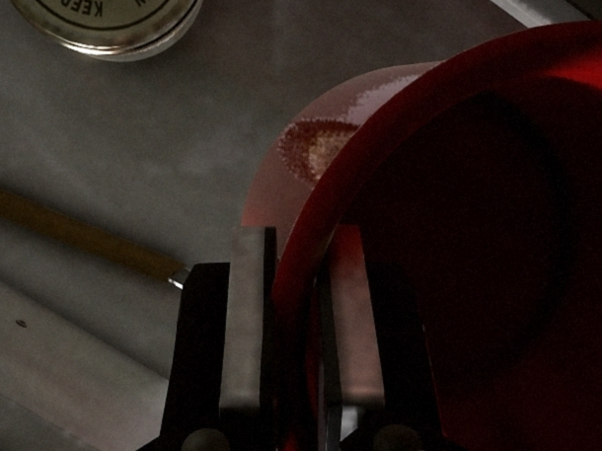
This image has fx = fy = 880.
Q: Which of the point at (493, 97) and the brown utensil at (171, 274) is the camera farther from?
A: the brown utensil at (171, 274)
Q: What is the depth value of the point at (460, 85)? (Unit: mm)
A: 117 millimeters
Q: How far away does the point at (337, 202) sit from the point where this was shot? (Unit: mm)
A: 116 millimeters
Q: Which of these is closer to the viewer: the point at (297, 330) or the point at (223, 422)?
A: the point at (223, 422)
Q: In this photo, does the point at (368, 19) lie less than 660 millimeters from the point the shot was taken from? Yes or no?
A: yes
